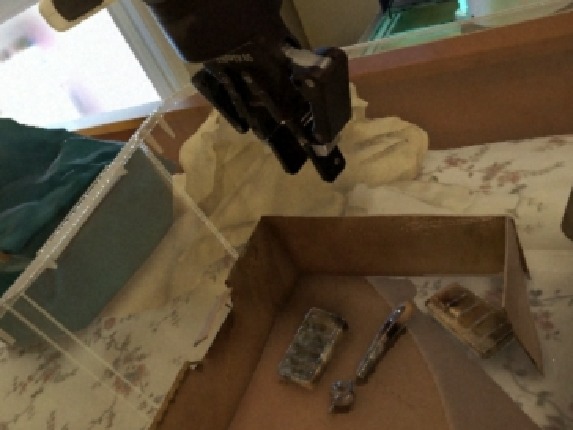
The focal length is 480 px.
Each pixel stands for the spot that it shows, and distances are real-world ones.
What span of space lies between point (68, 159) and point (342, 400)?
0.43 metres

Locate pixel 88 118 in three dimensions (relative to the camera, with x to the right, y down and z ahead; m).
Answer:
(-0.452, -0.220, 1.044)

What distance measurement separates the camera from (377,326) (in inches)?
20.79

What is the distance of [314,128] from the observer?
30.3 centimetres

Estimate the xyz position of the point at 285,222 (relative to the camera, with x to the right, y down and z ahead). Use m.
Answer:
(-0.003, 0.006, 0.565)

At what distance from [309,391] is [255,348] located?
0.254ft

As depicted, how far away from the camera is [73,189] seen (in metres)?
0.54

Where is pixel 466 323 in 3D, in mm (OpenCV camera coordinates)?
(160, 94, 480)

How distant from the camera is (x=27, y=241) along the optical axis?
477 millimetres

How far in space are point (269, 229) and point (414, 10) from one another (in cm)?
60.2

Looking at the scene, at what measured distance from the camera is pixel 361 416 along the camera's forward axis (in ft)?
1.54

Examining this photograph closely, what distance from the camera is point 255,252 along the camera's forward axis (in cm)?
55.9

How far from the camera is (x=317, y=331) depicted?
533 millimetres

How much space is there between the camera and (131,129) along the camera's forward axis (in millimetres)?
969

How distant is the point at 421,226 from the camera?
0.49m
